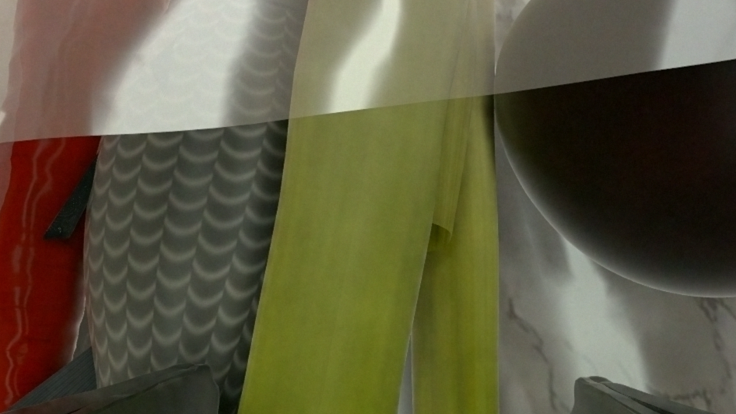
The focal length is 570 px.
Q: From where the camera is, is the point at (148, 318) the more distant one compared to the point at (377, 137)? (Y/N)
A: Y
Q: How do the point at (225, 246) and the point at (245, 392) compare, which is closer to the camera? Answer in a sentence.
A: The point at (245, 392) is in front.
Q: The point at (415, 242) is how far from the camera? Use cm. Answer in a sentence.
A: It's about 9.1 centimeters away.
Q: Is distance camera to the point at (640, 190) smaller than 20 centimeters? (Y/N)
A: Y
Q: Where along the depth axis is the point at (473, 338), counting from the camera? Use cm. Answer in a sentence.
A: The camera is 11.0 centimeters from the point at (473, 338).
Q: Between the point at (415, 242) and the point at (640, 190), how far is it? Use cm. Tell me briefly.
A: Somewhere around 4.1 centimeters.
